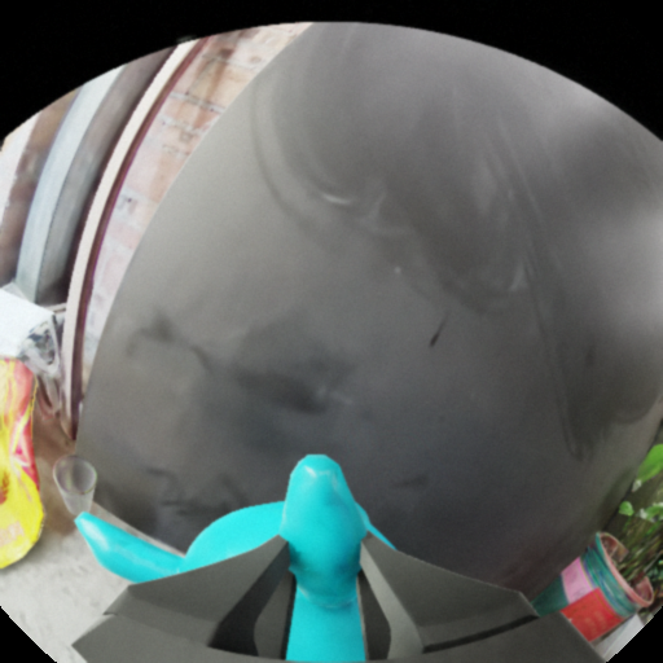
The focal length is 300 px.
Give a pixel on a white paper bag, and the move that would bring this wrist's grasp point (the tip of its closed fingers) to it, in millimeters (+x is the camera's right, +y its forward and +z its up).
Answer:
[23,320], offset (-546, 232, 97)

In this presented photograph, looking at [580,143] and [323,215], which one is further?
[580,143]

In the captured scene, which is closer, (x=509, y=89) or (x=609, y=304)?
(x=509, y=89)

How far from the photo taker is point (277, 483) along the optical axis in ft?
1.074

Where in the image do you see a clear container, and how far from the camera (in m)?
(74,478), 0.284 m

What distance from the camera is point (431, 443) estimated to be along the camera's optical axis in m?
0.343

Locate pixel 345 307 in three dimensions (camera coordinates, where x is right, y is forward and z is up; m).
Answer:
(0.014, 0.313, 0.025)

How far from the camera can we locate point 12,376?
0.278 meters

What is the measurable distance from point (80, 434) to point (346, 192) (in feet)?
1.547

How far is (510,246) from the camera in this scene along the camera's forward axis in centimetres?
32.6

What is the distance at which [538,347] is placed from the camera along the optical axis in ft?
1.137

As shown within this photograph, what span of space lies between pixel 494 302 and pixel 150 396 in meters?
0.432

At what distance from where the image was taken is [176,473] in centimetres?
31.3

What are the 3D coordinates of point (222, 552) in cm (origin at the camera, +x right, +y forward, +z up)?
(-5.2, 10.6, -10.4)

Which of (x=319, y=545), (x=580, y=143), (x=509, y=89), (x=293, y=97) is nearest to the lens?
(x=319, y=545)

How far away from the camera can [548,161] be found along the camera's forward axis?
320 mm

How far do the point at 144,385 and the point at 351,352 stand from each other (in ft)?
0.808

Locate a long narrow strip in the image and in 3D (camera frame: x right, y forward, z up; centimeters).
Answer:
[117,180], at (-34.5, 34.6, 24.3)

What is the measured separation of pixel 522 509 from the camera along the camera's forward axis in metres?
0.384

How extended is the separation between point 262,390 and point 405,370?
0.531 feet
